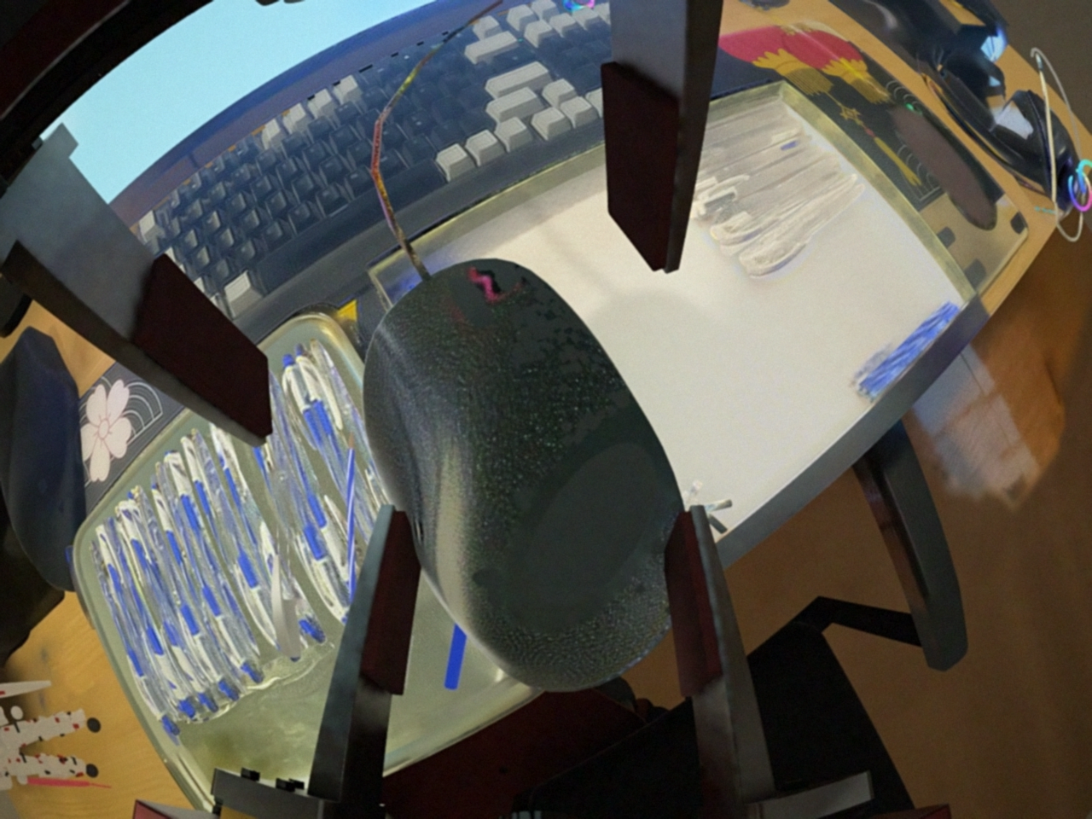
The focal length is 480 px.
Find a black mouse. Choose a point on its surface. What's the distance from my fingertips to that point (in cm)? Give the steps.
Where the fingertips would meet: pixel (541, 537), depth ≈ 12.1 cm
Black mouse: pixel (563, 559), depth ≈ 11.3 cm
Forward = object depth - fingertip depth = 11.3 - 12.1 = -0.8 cm
Right of the fingertips ≈ 0.5 cm
Down from the fingertips ≈ 0.3 cm
Total distance = √(forward² + right² + down²) = √((-0.8)² + 0.5² + 0.3²) = 1.0 cm
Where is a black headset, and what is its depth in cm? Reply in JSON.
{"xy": [973, 91], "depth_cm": 25.9}
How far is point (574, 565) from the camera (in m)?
0.11
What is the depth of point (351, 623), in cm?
8.9
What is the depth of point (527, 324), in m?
0.14
